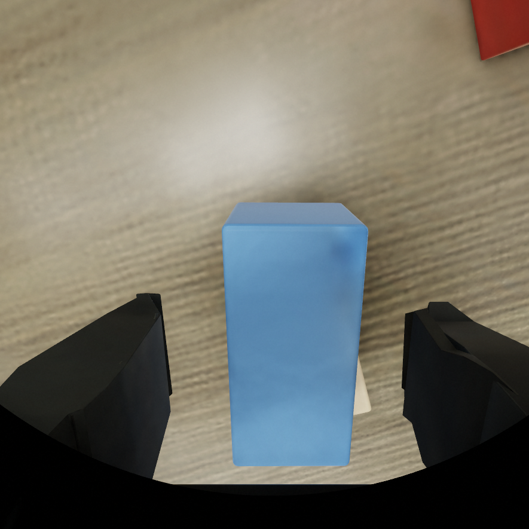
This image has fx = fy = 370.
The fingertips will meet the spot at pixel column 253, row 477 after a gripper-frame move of 1.2 cm left, 9.8 cm down and 5.4 cm forward.
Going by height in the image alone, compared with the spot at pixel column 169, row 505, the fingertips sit higher.
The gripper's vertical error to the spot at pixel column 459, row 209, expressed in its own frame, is 2.3 cm up.
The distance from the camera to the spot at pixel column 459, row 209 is 12.6 cm.
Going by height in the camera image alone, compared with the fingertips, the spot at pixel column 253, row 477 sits lower.
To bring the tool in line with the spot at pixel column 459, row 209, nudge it right.
